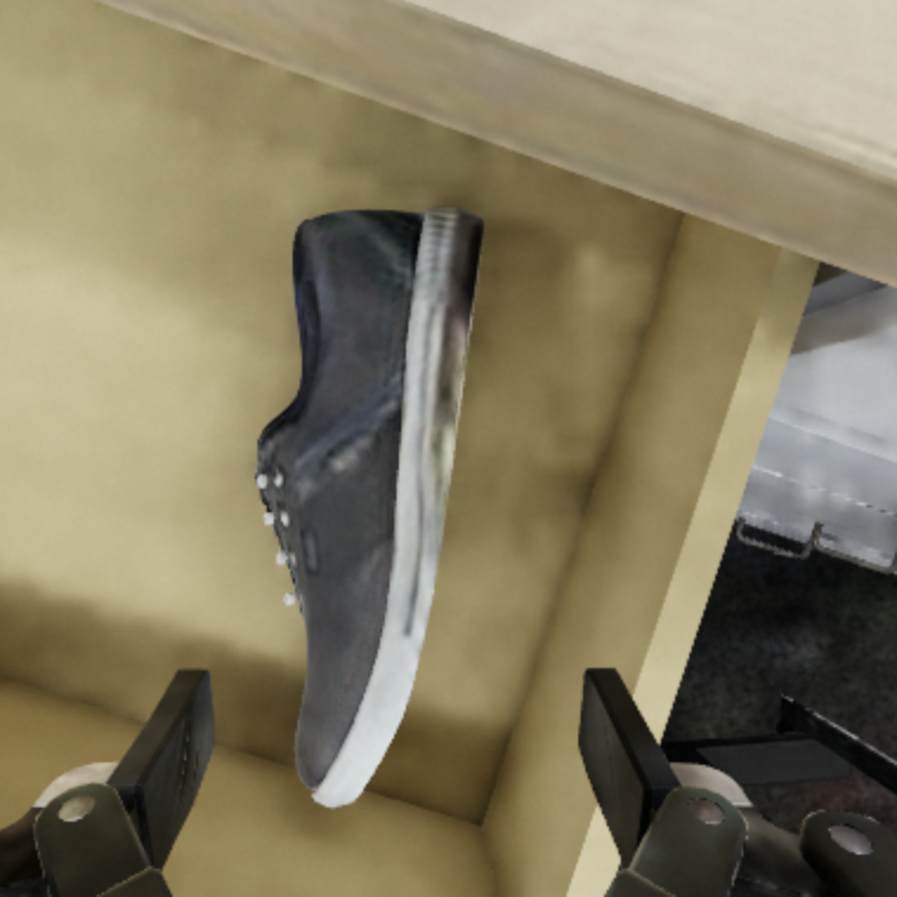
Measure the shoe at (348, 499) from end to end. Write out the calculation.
Real span ≈ 22.0 cm
Endpoints: (309, 788), (388, 210)
Span in pixels = √((388 - 309)² + (788 - 210)²) = 583 px
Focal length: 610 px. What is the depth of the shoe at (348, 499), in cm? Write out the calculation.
Depth = focal length × real span / span in pixels = 610 × 22.0 / 583 = 23.0 cm
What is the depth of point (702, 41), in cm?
12.2
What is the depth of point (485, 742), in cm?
28.9
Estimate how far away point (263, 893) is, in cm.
20.5
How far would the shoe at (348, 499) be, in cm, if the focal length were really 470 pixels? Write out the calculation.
Depth = focal length × real span / span in pixels = 470 × 22.0 / 583 = 17.7 cm
